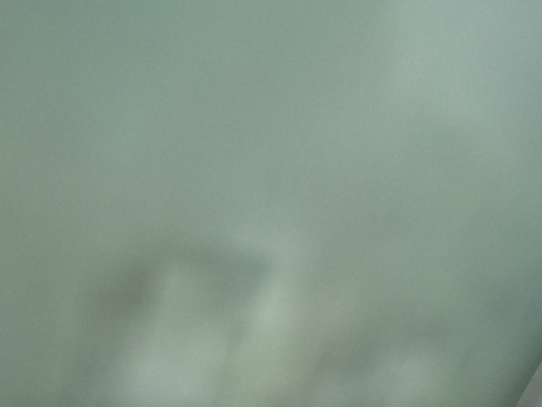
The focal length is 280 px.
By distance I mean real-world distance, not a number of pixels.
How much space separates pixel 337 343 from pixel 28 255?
0.13m

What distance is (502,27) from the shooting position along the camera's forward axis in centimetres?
10.9

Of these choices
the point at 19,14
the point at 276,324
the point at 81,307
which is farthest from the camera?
the point at 276,324

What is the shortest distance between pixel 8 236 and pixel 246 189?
0.255ft

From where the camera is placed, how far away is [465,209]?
0.13 meters

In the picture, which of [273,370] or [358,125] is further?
[273,370]

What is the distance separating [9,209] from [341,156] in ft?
0.37

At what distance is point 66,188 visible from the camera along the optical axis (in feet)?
0.29

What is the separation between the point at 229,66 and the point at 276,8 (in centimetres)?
2.3

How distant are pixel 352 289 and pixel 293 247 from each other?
0.04m

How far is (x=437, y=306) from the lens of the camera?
0.14m

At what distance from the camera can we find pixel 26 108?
0.08 meters

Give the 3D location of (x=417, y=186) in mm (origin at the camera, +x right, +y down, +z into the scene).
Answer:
(62, -7, 120)

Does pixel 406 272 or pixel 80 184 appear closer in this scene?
pixel 80 184

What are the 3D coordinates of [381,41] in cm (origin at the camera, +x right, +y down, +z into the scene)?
(3.9, -5.7, 10.0)

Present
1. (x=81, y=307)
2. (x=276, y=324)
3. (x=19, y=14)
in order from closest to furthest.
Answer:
(x=19, y=14)
(x=81, y=307)
(x=276, y=324)

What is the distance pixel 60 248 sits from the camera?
0.09 metres

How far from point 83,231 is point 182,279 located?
0.122 ft

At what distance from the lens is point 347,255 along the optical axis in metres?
0.12

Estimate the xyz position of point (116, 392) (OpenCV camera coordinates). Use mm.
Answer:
(-62, 76, 113)

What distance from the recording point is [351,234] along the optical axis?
11.9 centimetres

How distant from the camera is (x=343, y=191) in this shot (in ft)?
0.37

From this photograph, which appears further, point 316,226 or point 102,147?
point 316,226
